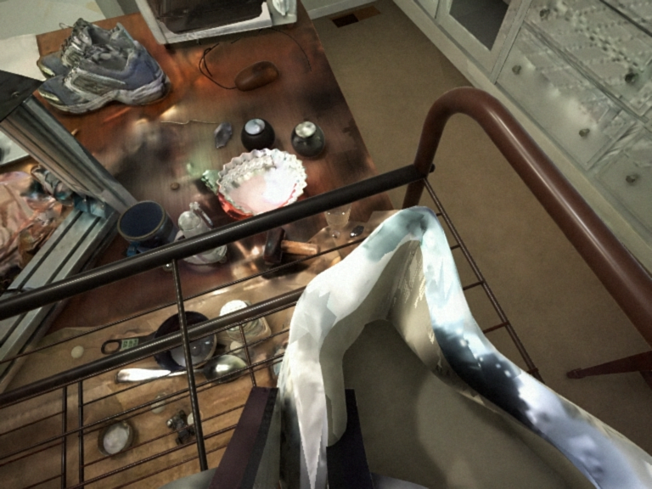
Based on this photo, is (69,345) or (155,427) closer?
(155,427)

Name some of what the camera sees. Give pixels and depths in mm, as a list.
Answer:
- dark brown wire rack [622,290]: 127 mm
- drawer [542,74]: 1473 mm

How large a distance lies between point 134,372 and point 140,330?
0.065 m

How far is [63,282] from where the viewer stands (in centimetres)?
24.0

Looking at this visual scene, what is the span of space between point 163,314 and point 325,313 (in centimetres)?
56.9

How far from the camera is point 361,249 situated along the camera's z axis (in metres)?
0.075

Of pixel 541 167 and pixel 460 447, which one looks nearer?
pixel 460 447

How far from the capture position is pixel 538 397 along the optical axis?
0.214 feet

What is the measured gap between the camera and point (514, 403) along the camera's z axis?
0.066m

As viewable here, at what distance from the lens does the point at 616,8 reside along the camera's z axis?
1106 mm

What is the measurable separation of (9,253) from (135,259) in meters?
0.573

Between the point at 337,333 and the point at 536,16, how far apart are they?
1850 mm

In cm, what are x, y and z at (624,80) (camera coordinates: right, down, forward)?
(104.5, -57.5, 118.4)

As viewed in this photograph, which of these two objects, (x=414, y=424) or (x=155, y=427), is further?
(x=155, y=427)

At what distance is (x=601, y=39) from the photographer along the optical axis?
1.204m

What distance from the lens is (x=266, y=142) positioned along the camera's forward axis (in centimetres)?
66.5

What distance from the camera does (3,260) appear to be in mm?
610

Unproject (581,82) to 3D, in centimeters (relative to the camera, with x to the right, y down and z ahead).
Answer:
(100.9, -63.7, 133.2)
